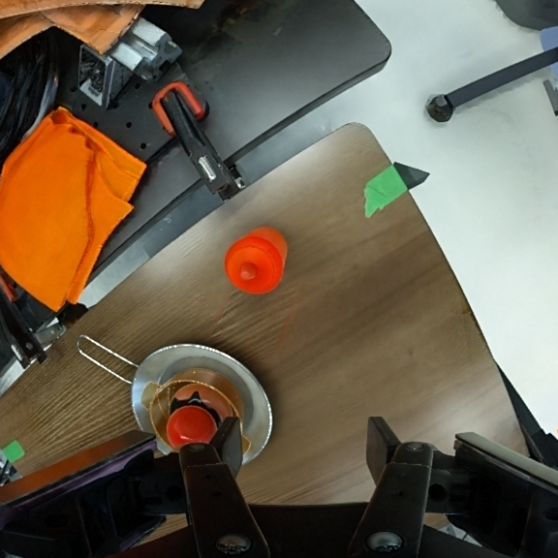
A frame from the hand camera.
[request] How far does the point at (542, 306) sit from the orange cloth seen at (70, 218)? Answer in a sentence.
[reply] The 3D distance between the orange cloth seen at (70, 218) and the point at (542, 306) comes to 1251 millimeters.
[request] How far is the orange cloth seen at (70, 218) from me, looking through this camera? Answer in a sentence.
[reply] The orange cloth seen at (70, 218) lies at roughly 275 millimeters from the camera.
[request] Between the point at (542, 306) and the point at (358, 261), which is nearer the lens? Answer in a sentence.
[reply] Between the point at (358, 261) and the point at (542, 306), the one closer to the camera is the point at (358, 261).
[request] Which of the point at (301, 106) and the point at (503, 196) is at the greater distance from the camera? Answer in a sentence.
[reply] As for the point at (301, 106) and the point at (503, 196), the farther away is the point at (503, 196).
